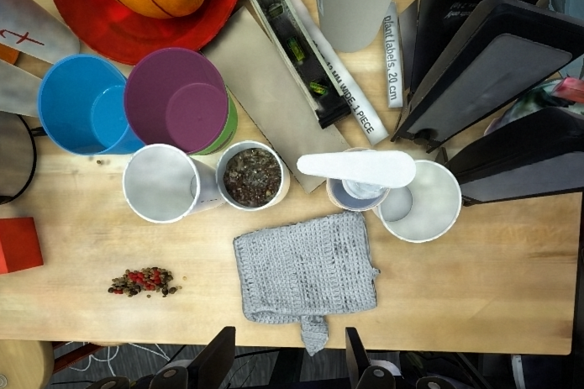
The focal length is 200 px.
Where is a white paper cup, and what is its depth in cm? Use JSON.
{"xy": [154, 184], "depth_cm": 23.4}
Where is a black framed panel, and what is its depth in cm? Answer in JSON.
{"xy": [488, 173], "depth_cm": 17.7}
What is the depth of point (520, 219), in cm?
27.9
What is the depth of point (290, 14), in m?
0.26
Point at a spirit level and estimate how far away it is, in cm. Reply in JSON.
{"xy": [302, 47], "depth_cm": 26.2}
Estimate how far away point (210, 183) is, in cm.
22.9
